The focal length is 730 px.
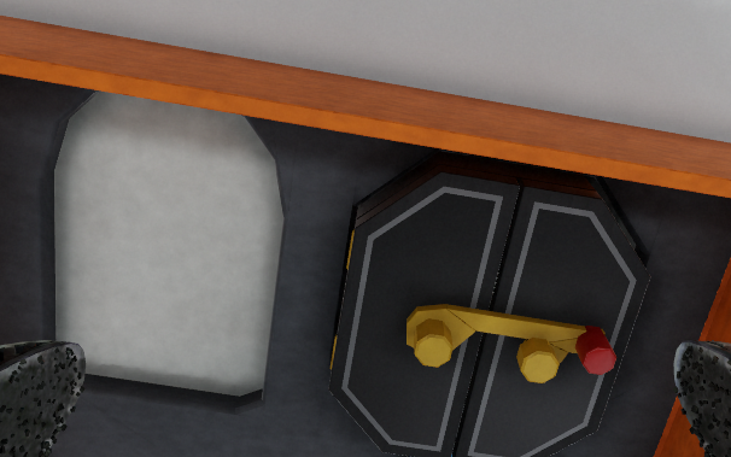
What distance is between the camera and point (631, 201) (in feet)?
0.626

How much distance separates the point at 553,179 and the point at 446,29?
0.047 metres

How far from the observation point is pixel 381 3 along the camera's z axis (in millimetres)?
188

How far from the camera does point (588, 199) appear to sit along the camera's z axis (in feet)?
0.580

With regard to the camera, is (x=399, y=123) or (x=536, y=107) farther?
(x=536, y=107)

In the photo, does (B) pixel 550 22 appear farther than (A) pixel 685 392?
Yes

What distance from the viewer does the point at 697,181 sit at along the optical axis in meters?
0.154

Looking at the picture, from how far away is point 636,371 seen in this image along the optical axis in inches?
8.22

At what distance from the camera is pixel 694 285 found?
198mm

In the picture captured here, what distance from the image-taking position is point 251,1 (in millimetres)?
189

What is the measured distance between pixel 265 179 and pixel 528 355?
8.4cm

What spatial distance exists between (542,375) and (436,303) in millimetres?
32

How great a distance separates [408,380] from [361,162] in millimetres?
60

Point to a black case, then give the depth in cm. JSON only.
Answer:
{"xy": [419, 228], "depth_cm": 18.1}

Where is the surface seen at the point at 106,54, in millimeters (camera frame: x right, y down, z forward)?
(-57, -39, 168)

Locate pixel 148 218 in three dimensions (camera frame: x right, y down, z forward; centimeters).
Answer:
(-6.0, -0.2, 20.7)

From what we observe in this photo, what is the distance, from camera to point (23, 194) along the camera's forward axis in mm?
197
